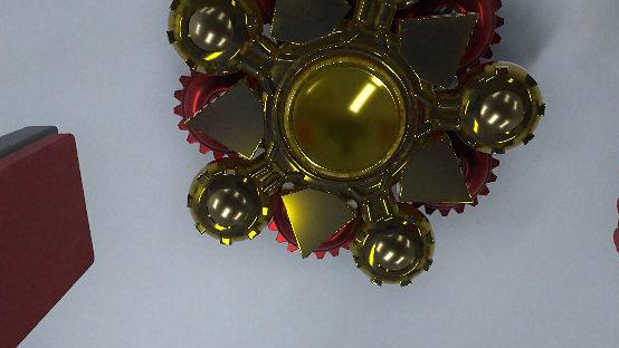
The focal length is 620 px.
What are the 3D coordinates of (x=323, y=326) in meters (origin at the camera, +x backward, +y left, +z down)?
(-0.162, -0.004, 0.040)

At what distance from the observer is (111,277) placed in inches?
6.33

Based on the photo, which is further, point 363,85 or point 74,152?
point 363,85

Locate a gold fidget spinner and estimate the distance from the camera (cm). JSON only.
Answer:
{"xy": [364, 116], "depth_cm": 11.9}

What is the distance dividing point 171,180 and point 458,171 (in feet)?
0.23

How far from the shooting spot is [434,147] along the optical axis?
121 mm

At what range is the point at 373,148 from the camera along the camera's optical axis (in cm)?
11.9

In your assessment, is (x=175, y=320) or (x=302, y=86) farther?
(x=175, y=320)

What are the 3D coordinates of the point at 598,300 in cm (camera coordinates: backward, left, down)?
(-15.6, -7.4, 3.2)

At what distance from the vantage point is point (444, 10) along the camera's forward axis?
12.5 cm

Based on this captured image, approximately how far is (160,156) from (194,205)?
2.9 cm

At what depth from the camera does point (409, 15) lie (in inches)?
5.00

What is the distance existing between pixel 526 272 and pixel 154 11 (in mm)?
110

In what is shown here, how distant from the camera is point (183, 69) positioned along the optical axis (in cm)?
14.4

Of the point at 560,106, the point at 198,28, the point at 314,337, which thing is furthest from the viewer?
the point at 314,337

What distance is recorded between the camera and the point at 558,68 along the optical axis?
140 mm

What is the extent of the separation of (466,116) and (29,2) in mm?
100

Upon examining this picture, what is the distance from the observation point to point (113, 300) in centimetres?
16.3
